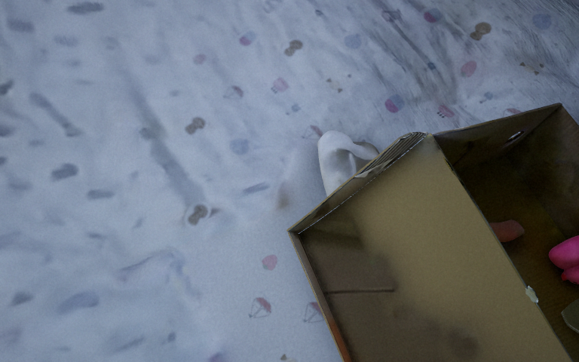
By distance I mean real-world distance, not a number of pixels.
The distance of the point at (43, 82) from the point at (393, 7) is about 49 centimetres.
The z-distance from the camera to the point at (53, 283) is 57 centimetres.
The camera is separated from the point at (43, 82) by 69 centimetres.
The camera's distance to the point at (444, 278) comes out to 43 centimetres.
